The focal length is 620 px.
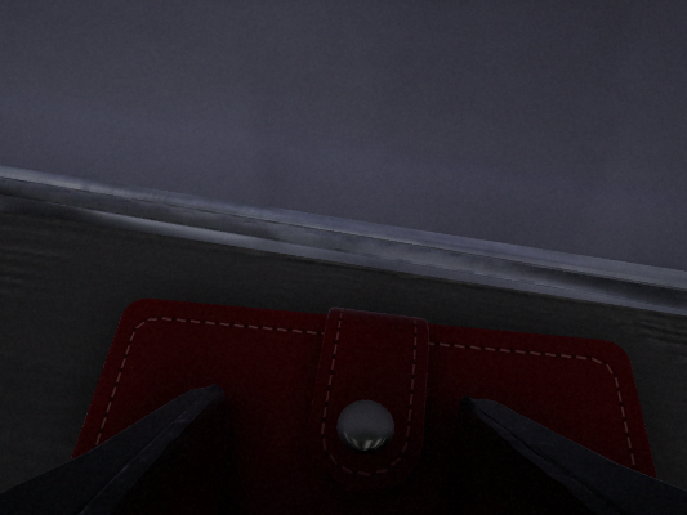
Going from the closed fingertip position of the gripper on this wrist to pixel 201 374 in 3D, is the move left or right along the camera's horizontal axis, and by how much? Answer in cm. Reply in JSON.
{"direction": "left", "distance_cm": 2.7}

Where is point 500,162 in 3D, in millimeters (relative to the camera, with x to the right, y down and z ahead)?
(45, -27, 181)

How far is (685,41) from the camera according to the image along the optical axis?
0.474 feet

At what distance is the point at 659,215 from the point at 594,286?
0.104 feet

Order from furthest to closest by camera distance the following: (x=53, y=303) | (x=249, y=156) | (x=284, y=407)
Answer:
(x=249, y=156) > (x=53, y=303) > (x=284, y=407)

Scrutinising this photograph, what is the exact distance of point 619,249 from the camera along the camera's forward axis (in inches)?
7.90

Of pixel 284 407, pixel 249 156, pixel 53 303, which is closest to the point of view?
pixel 284 407

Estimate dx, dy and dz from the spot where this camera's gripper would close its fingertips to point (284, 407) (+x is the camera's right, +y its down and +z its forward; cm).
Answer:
(-1.1, 0.7, 1.3)

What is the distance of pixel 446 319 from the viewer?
0.511ft

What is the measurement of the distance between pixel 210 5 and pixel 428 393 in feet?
0.356

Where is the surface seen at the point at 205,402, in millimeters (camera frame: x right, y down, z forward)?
(-21, 22, 95)

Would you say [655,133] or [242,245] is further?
[242,245]

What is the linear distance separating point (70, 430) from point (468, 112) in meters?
0.126

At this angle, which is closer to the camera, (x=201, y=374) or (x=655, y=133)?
(x=201, y=374)

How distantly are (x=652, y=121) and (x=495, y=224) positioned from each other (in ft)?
0.180

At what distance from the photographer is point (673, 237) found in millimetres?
193

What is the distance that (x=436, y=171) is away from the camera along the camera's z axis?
7.38 inches

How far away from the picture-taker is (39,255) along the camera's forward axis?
162 millimetres

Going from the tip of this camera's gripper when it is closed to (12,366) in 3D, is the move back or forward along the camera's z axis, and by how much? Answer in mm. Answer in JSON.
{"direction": "forward", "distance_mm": 37}

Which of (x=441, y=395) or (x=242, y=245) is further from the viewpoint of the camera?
(x=242, y=245)

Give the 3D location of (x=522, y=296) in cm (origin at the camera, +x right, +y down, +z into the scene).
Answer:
(4.6, 1.0, 16.1)

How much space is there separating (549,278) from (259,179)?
0.331ft

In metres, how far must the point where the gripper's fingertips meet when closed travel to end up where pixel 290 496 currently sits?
0.022

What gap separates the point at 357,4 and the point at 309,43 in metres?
0.017

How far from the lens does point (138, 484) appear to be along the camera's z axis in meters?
0.061

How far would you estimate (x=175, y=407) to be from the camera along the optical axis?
0.301 ft

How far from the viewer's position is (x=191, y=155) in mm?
199
